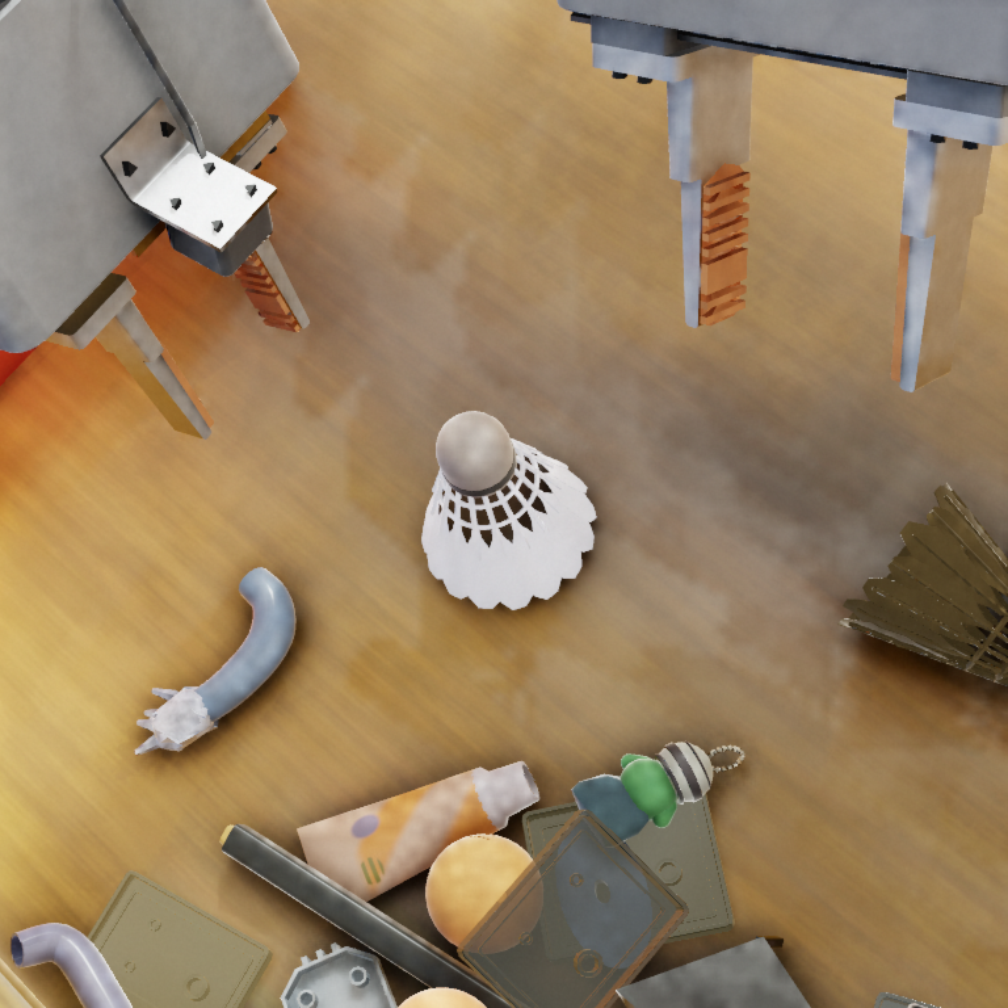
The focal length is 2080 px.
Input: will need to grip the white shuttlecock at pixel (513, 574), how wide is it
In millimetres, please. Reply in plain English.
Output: I'd put it at 59mm.
